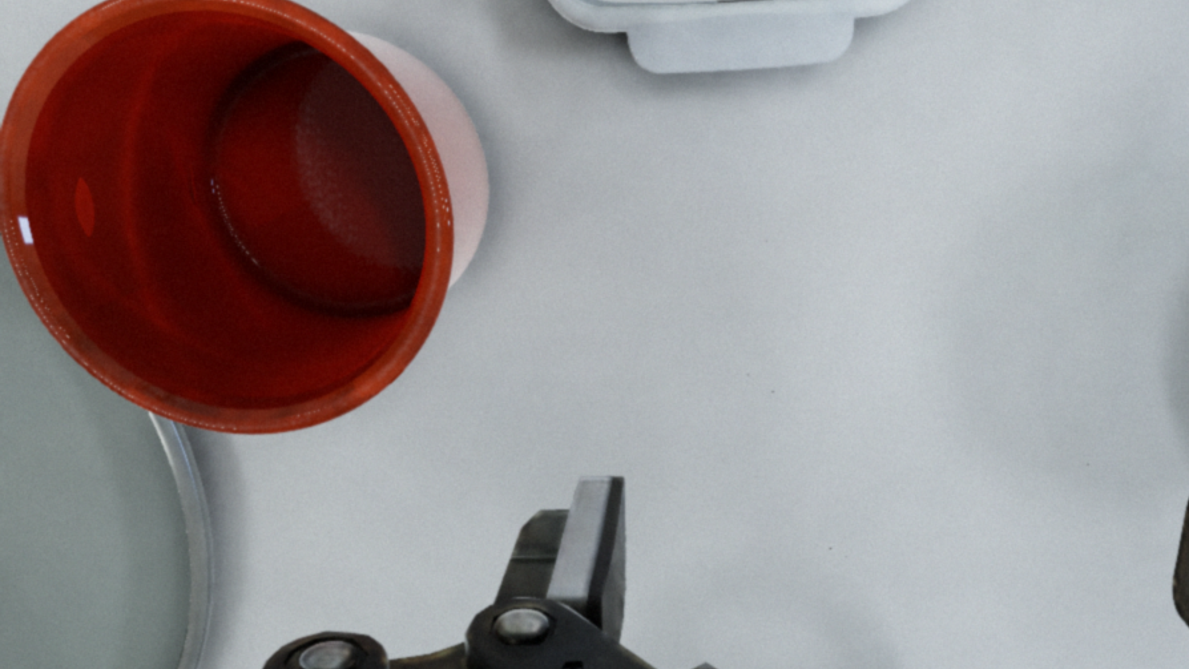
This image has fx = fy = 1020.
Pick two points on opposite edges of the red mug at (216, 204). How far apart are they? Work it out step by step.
Actual size ≈ 9.2 cm
Opposite edges: (5, 112), (443, 303)
Apparent size = √((443 − 5)² + (303 − 112)²) = 478 px
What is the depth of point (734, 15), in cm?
25.2
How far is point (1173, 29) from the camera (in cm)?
27.6
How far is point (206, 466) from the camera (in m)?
0.31
